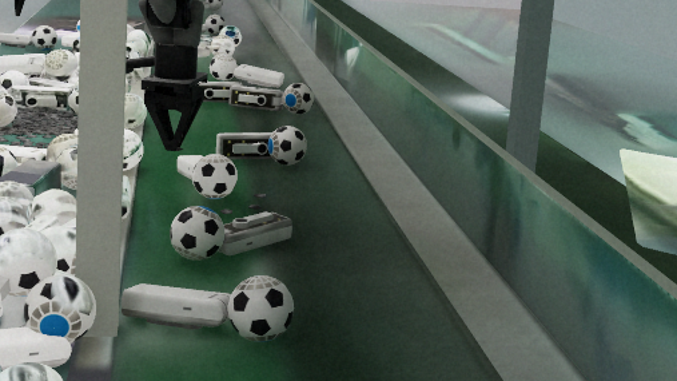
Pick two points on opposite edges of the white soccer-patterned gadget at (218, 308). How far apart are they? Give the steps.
True size ≈ 17.7 cm
Edge pixels: (121, 308), (293, 308)
Size in pixels = 293 − 121 = 172 px
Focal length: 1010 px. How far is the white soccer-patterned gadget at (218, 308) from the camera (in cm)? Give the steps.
Distance from the camera = focal length × true size / size in pixels = 1010 × 17.7 / 172 = 103.9 cm
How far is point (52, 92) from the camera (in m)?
1.901
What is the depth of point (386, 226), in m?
1.372
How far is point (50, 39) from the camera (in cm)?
255.5
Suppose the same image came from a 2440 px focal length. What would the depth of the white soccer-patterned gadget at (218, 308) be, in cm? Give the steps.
Distance from the camera = focal length × true size / size in pixels = 2440 × 17.7 / 172 = 251.1 cm
